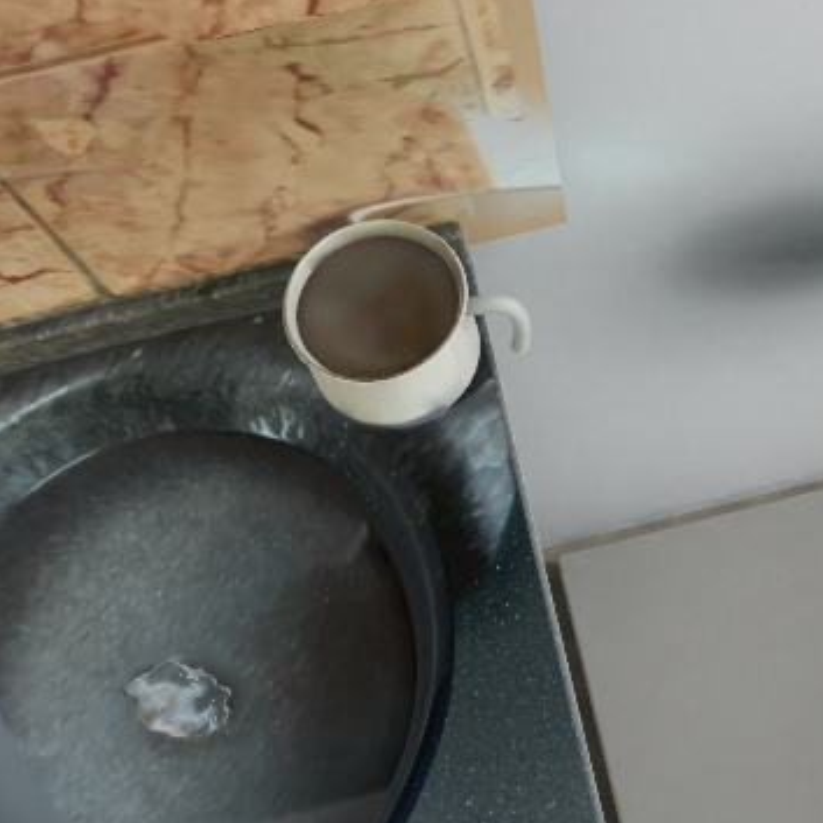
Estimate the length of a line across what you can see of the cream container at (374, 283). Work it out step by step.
Actual span ≈ 16.1 cm
Edge pixels: (335, 231), (457, 398)
Apparent span = √((457 − 335)² + (398 − 231)²) = 207 px
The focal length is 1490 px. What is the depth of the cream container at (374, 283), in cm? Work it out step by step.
Depth = focal length × actual span ÷ apparent span = 1490 × 16.1 ÷ 207 = 115.9 cm
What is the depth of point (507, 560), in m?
1.131
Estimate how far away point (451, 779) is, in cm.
105.9
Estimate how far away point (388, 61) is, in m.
1.018
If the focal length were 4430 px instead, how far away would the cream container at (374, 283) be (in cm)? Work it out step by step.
Depth = focal length × actual span ÷ apparent span = 4430 × 16.1 ÷ 207 = 344.6 cm
